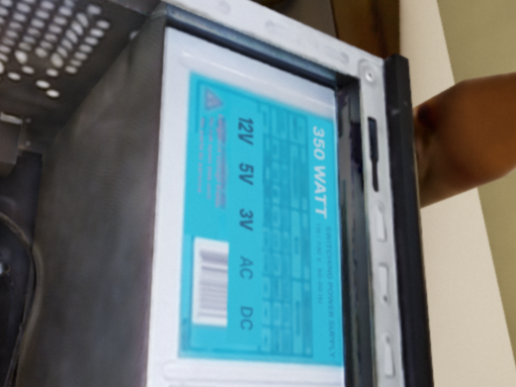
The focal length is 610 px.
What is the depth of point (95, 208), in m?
0.226
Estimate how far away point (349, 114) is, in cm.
25.3
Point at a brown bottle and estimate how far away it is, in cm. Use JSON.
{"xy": [480, 121], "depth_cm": 36.1}
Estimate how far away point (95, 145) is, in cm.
23.9
